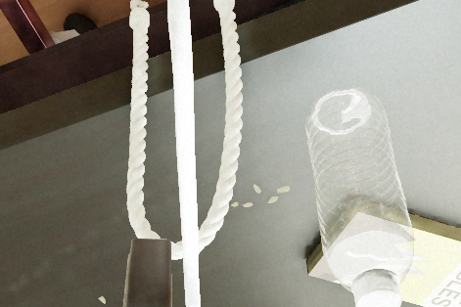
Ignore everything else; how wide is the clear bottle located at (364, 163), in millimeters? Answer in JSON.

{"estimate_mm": 59}

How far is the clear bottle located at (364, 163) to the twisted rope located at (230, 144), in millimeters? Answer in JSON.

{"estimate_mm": 95}

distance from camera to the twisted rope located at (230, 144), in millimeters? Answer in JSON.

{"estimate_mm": 657}

